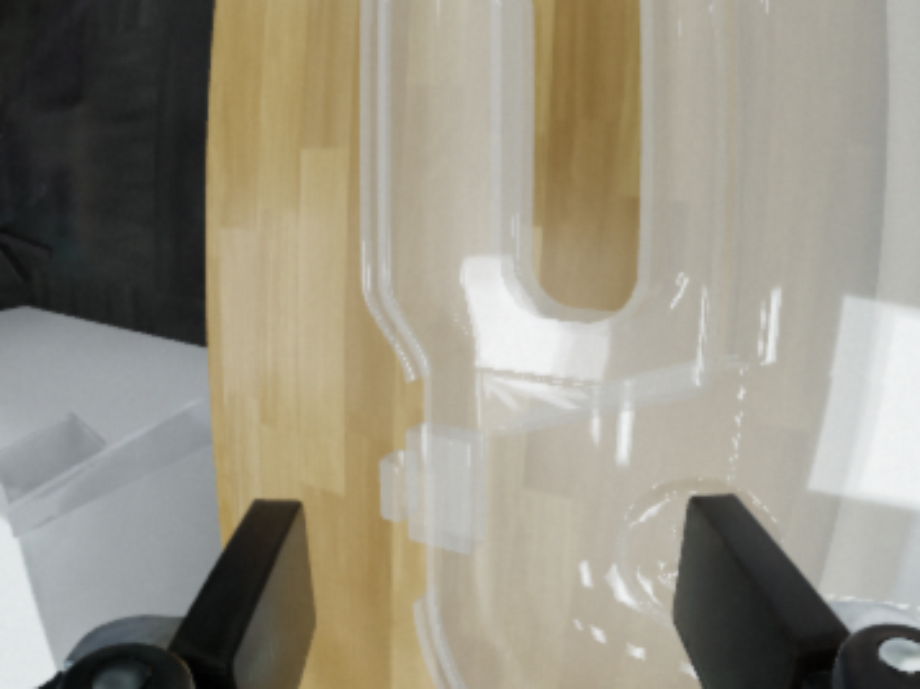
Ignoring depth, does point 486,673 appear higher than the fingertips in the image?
No.

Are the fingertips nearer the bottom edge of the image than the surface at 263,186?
Yes.

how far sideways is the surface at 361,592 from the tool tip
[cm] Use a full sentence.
The left/right gap between the gripper fingers and the surface at 361,592 measures 5.6 centimeters to the left.

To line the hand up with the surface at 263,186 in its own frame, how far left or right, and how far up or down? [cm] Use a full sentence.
Aligning the claw with the surface at 263,186 in the tool frame takes 9.8 centimeters to the left and 5.7 centimeters up.

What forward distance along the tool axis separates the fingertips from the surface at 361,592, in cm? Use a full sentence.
The forward offset of the surface at 361,592 from the gripper's fingertips along the tool axis is 21.2 centimeters.

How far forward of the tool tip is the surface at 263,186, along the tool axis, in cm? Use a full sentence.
The forward offset of the surface at 263,186 from the gripper's fingertips along the tool axis is 23.4 centimeters.

